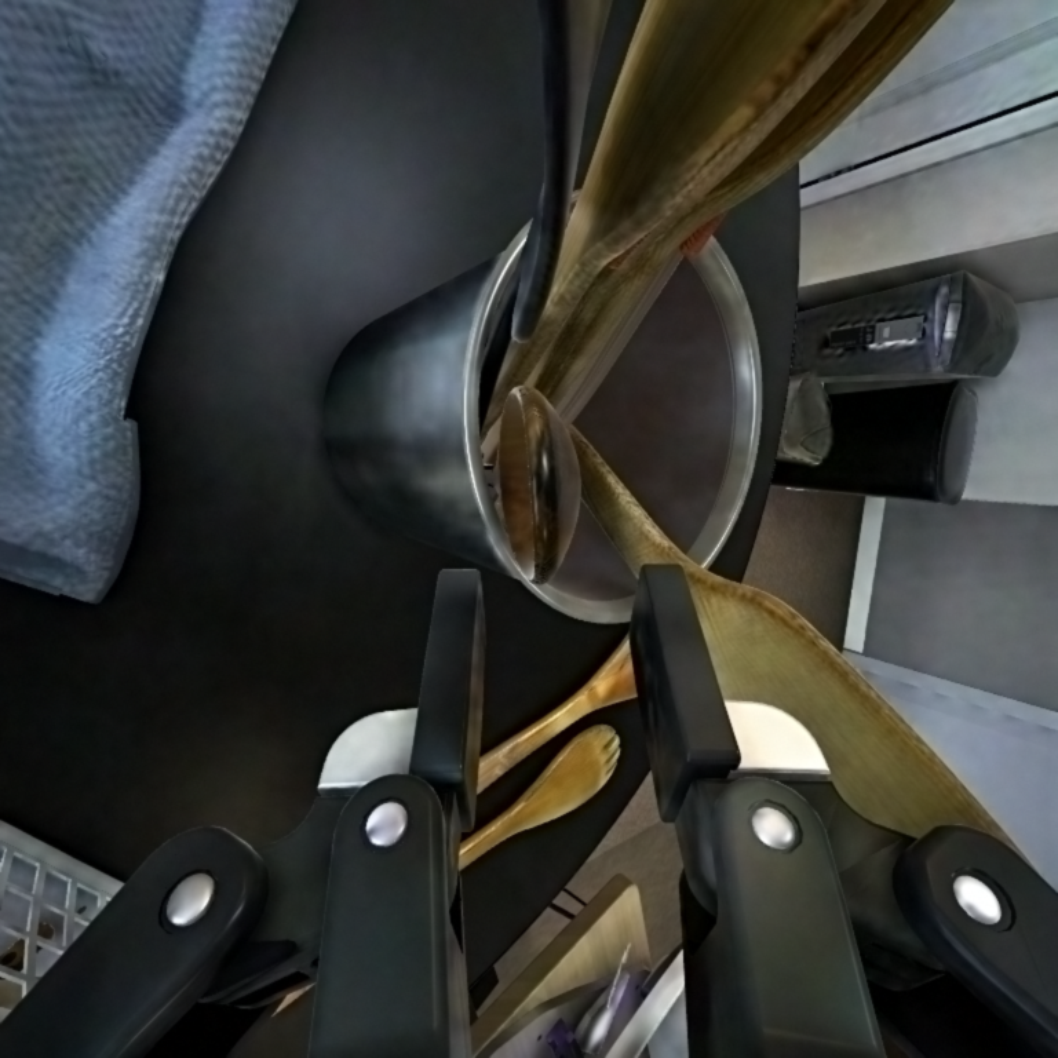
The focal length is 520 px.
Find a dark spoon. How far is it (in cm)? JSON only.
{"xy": [533, 427], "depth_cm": 8.7}
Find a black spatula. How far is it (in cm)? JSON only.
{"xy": [562, 98], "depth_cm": 3.9}
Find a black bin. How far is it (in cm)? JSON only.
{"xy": [934, 437], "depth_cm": 136.5}
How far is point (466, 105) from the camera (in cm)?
28.7
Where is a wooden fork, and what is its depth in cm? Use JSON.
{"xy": [568, 772], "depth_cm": 39.6}
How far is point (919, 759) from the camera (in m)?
0.105
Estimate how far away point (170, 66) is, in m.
0.198
